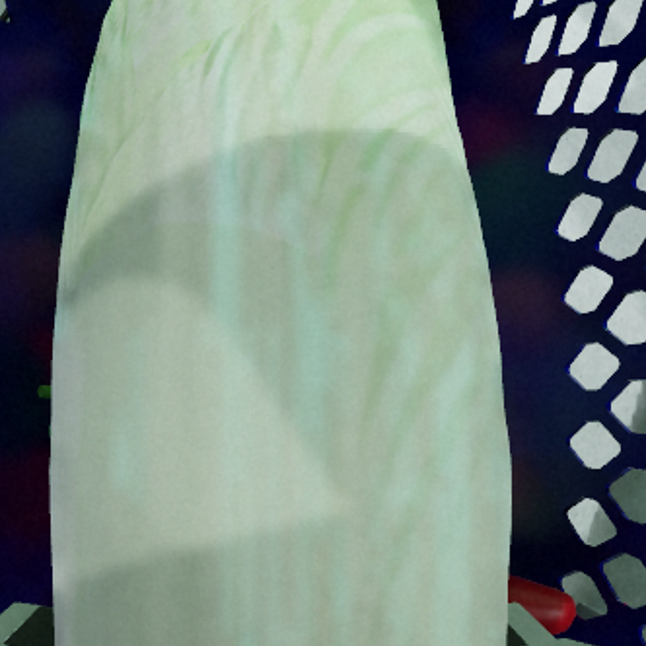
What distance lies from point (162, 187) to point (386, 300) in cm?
3.2

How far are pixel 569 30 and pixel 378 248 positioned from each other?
22.44 inches

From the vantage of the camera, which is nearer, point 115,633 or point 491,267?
point 115,633

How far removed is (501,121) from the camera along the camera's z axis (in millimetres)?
249

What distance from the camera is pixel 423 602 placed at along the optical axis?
0.048 m

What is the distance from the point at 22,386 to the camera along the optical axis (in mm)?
236

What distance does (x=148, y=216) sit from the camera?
65 mm

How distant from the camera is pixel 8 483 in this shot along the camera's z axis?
0.216 metres

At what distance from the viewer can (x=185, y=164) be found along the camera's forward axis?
6.5cm

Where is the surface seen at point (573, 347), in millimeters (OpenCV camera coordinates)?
(97, 9, 194)

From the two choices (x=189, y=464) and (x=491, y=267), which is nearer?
(x=189, y=464)

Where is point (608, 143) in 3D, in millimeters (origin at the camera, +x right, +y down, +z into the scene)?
(276, -172, 450)

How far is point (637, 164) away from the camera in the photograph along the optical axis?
15.3 cm

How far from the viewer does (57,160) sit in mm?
270

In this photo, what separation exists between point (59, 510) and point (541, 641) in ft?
0.232

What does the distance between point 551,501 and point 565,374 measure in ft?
0.169
